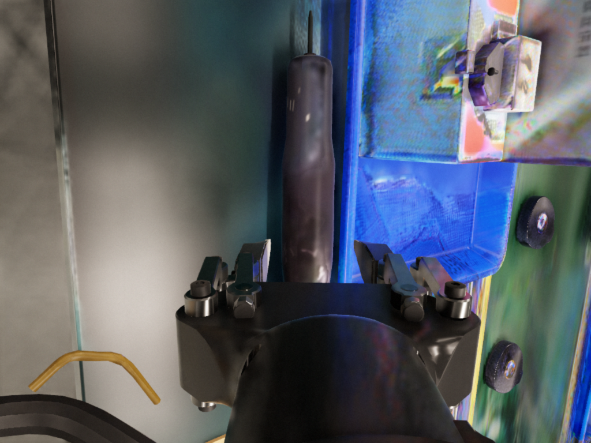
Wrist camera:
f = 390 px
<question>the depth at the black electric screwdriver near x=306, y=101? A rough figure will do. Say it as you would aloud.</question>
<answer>Twenty-five centimetres.</answer>
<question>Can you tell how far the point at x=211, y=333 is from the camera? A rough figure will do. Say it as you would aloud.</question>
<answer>Eleven centimetres.</answer>
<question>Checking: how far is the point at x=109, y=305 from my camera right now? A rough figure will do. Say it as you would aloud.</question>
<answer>Twenty-three centimetres.</answer>
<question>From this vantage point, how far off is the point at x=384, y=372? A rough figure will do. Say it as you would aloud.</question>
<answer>Seven centimetres.</answer>
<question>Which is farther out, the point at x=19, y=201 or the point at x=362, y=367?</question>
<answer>The point at x=19, y=201.</answer>
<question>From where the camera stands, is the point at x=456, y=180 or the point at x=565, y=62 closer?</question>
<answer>The point at x=565, y=62.</answer>
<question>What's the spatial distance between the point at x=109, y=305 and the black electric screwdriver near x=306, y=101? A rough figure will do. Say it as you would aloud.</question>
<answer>Seventeen centimetres.</answer>
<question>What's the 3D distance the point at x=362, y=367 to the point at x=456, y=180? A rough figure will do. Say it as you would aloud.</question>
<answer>Thirty-eight centimetres.</answer>
